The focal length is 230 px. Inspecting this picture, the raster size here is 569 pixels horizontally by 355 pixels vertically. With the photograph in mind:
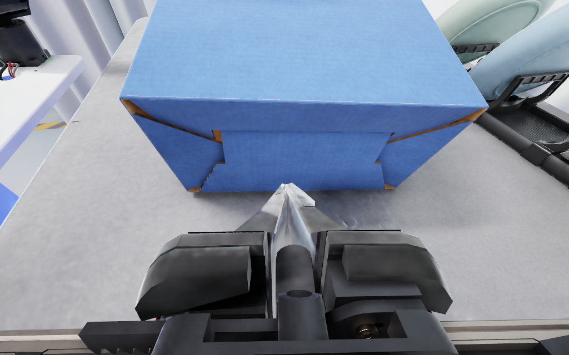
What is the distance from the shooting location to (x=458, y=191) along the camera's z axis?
0.257 metres

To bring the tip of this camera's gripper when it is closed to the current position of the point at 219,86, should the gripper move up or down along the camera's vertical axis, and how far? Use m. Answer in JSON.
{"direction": "up", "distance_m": 0.061}

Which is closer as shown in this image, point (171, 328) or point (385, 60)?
point (171, 328)

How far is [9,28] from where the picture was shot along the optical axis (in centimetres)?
36.4

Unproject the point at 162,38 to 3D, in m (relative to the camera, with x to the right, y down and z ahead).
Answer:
(-0.078, -0.089, 0.147)

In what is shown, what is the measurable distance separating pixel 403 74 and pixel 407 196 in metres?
0.142

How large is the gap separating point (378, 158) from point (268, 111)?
0.398 ft

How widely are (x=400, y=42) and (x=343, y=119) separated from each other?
0.077m

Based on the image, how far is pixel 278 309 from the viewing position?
1.94 inches

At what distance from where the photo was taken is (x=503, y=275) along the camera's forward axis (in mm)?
193

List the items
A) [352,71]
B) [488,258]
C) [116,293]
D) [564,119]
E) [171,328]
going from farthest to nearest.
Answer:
[564,119] → [488,258] → [116,293] → [352,71] → [171,328]

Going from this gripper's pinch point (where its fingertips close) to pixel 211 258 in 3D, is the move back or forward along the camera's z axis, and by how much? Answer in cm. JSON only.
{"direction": "back", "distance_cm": 8.4}

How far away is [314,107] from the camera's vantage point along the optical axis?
137mm

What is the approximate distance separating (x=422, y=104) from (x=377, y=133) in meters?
0.042

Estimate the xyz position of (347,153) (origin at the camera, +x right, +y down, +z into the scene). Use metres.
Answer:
(0.053, -0.021, 0.196)

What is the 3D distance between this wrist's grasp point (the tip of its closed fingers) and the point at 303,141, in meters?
0.055

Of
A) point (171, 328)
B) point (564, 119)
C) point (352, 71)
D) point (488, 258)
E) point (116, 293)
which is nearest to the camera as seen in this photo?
point (171, 328)

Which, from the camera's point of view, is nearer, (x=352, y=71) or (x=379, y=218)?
(x=352, y=71)

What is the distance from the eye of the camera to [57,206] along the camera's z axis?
218 mm

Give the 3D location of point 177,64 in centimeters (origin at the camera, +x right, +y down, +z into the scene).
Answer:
(-6.4, -6.8, 13.7)

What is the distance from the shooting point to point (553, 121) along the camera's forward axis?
343 millimetres

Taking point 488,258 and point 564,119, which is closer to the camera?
point 488,258

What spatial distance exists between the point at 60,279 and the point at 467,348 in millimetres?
249

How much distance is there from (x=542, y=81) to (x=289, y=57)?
387 mm

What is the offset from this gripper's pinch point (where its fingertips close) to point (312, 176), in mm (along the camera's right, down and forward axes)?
(26, -11, 79)

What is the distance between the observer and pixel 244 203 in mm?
231

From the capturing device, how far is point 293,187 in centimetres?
13.0
